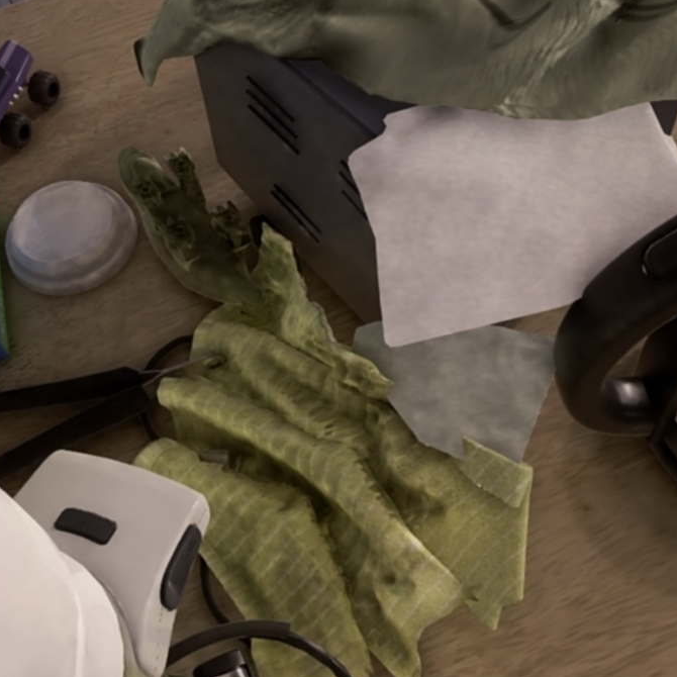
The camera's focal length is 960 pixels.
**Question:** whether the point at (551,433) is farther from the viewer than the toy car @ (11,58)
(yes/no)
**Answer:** no

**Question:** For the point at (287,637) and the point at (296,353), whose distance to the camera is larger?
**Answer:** the point at (296,353)

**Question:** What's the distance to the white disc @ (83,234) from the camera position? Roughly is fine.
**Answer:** 65 cm

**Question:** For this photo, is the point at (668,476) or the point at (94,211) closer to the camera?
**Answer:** the point at (668,476)

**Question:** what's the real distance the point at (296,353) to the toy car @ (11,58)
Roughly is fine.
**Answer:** 34 cm

